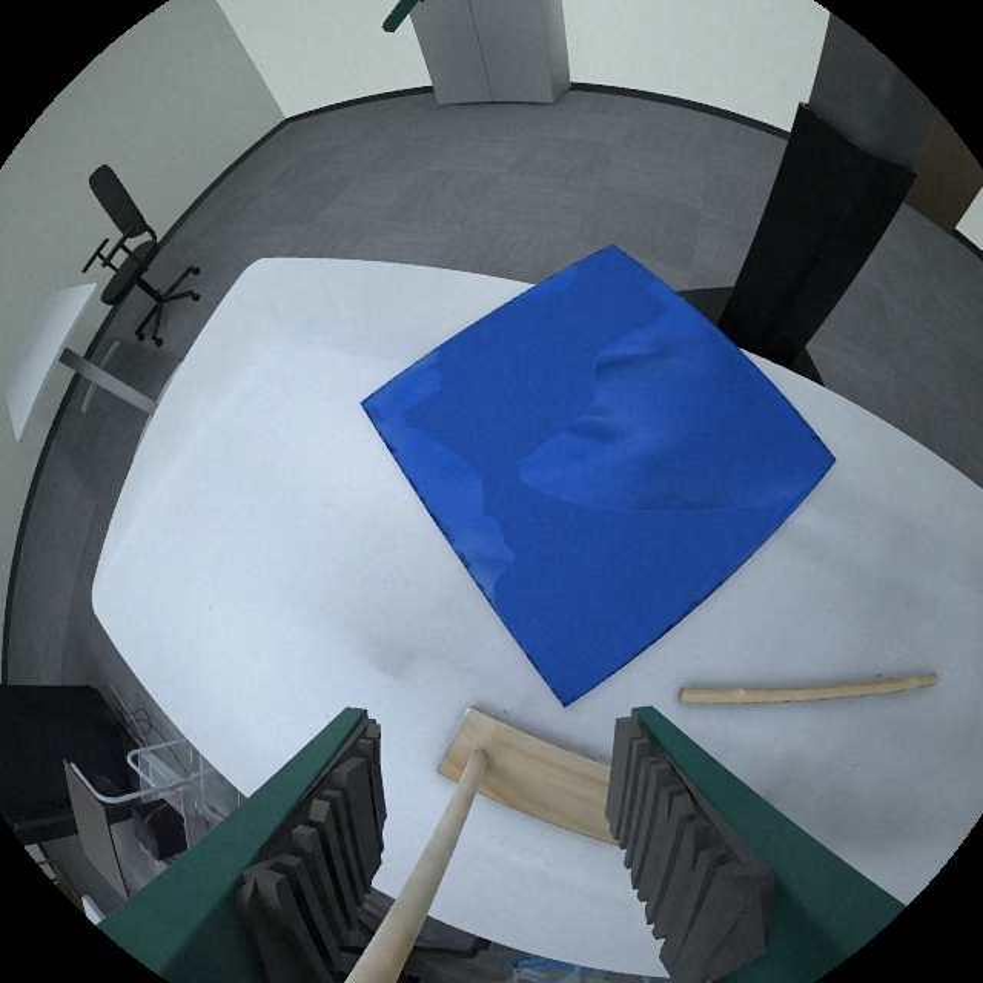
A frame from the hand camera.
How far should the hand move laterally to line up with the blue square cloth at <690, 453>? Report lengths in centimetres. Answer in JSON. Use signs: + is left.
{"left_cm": -20}
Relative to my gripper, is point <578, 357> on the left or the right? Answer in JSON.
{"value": "right"}
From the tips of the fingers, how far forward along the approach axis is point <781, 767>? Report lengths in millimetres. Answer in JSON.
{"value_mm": 235}
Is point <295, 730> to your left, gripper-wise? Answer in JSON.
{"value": true}
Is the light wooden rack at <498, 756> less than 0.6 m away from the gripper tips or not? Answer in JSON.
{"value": true}
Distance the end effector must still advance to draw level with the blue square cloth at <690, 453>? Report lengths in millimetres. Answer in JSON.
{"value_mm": 303}
